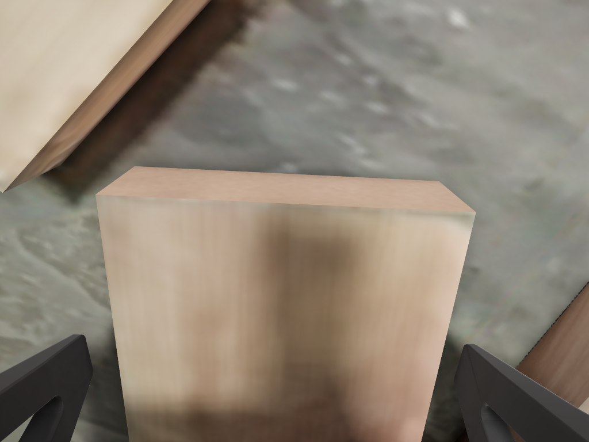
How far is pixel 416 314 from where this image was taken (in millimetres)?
100

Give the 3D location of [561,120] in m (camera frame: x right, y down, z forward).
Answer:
(0.070, -0.026, 0.107)

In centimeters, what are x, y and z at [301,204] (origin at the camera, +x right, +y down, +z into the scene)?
(0.2, -0.4, 8.9)

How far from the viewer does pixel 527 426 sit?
0.080 m

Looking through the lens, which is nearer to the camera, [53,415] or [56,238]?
[53,415]

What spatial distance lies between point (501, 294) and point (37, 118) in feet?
0.435

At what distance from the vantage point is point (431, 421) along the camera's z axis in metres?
0.147

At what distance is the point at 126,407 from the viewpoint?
110mm

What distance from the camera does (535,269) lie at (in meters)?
0.124

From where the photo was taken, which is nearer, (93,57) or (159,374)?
(93,57)

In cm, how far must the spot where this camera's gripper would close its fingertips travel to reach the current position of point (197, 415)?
2.8

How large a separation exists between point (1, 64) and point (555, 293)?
0.510ft

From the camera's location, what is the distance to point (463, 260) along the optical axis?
0.094 meters

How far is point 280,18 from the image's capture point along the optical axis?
0.317 feet

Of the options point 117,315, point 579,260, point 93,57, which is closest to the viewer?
point 93,57

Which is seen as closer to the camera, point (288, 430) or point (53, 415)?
point (53, 415)

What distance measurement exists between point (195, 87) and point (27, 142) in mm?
40

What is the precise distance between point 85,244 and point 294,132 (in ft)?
0.227

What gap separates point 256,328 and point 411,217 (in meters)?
0.046

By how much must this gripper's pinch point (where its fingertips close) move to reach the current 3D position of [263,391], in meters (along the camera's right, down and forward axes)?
(-0.004, 0.009, -0.001)

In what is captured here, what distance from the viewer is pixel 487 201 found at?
0.115 metres

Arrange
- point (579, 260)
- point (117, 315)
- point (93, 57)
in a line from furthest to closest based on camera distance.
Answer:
point (579, 260)
point (117, 315)
point (93, 57)

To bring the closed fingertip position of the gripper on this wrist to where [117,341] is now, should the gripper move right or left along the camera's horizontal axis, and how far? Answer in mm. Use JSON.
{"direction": "left", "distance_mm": 40}

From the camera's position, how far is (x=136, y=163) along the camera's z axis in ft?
0.359

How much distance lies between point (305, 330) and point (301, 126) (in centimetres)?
5.2

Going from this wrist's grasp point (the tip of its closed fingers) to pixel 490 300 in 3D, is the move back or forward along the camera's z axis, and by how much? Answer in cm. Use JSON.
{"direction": "forward", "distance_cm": 1.9}

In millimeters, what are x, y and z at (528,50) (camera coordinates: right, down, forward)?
(58, -42, 100)
